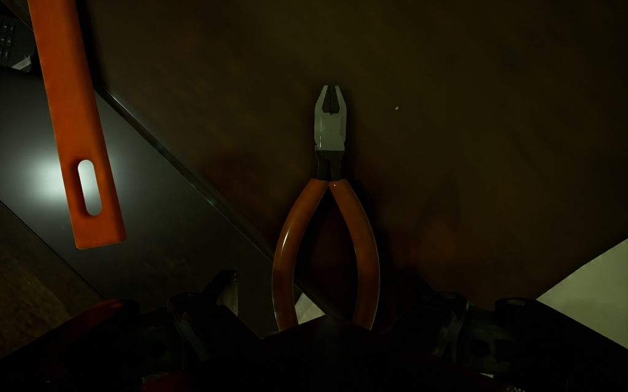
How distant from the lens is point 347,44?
174 mm

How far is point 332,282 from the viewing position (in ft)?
0.59

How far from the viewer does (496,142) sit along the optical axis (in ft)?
0.58

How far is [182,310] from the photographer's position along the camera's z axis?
0.354 ft

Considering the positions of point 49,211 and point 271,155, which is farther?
point 49,211

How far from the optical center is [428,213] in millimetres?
178

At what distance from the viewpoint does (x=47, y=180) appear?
1.412 ft

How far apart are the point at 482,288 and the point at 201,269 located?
1.108 feet

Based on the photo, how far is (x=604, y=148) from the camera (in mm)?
176

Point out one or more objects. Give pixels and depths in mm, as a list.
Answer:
- spatula (53, 45): 164 mm

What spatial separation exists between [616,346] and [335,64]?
14.5 centimetres

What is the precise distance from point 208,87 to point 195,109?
0.01 meters

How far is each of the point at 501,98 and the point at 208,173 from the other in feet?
0.47

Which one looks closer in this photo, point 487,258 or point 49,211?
point 487,258

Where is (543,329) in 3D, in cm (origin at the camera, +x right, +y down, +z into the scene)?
(5.9, 3.4, 9.5)

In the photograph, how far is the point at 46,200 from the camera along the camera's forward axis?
16.98 inches

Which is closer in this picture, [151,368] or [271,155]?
[151,368]

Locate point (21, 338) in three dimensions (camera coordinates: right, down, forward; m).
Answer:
(-0.353, 0.172, 0.444)
